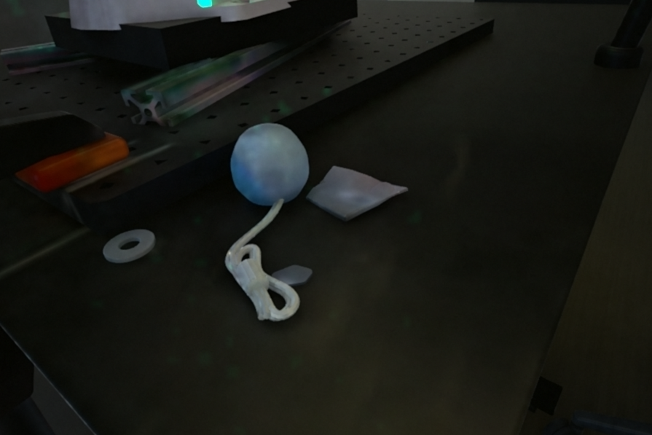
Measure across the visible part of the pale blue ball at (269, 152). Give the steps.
Real size ≈ 3.5 cm
Edge pixels: (269, 123), (269, 205)
Size in pixels = 205 − 123 = 82 px
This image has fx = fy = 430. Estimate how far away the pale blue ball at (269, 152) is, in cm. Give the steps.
Depth = focal length × real size ÷ size in pixels = 430 × 3.5 ÷ 82 = 18.4 cm
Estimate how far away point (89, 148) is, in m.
0.186
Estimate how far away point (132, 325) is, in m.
0.133
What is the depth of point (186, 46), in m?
0.274
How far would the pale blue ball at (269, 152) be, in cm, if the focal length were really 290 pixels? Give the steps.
Depth = focal length × real size ÷ size in pixels = 290 × 3.5 ÷ 82 = 12.4 cm
